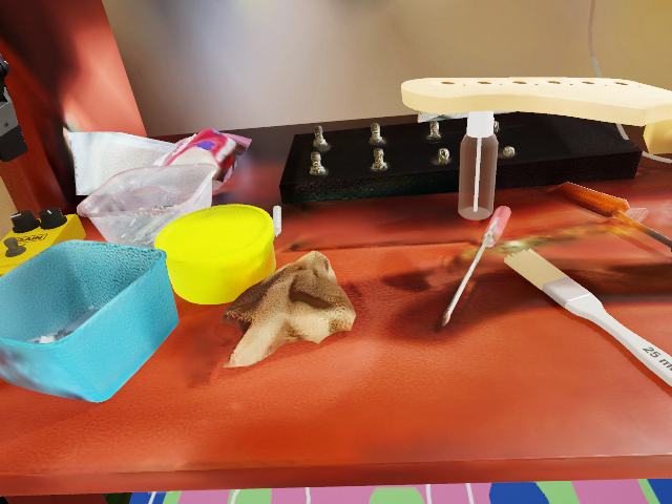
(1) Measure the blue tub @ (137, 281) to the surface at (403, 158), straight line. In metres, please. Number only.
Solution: 0.319
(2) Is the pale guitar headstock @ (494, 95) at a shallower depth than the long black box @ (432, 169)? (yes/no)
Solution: yes
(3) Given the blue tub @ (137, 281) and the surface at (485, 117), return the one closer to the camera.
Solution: blue tub @ (137, 281)
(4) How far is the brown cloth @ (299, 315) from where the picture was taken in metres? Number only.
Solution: 0.327
